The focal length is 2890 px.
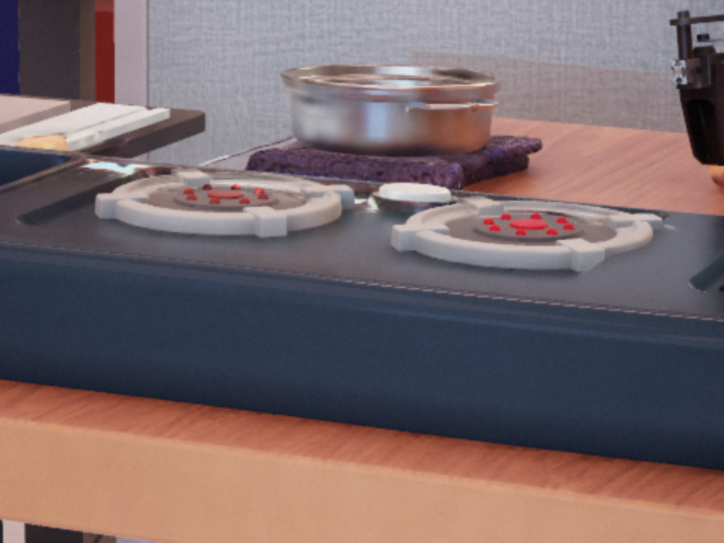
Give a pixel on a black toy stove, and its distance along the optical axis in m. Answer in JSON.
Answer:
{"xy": [472, 273], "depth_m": 0.898}

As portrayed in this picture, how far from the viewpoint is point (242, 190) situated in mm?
1014

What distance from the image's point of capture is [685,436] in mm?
851

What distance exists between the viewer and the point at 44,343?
92.9 cm

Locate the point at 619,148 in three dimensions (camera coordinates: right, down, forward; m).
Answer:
(0.122, -0.058, 1.371)

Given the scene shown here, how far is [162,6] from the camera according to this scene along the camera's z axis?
66.16 inches

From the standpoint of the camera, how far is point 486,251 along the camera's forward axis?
92.4cm

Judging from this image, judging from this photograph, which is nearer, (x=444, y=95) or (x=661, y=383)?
(x=661, y=383)

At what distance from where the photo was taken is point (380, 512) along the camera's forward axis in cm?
85.3

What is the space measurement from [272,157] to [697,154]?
18.4 centimetres

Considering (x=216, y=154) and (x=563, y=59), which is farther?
(x=216, y=154)

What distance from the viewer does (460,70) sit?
1.32m

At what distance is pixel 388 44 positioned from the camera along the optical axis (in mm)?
1593

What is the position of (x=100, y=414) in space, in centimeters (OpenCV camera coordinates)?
(-8.2, 4.5, 90.4)

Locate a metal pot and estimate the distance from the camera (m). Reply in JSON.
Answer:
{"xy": [365, 107], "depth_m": 1.240}

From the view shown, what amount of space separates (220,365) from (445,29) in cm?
68.9

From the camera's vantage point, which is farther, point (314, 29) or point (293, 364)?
point (314, 29)

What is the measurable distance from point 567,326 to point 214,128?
835 millimetres

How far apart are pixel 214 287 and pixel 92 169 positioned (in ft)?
0.55
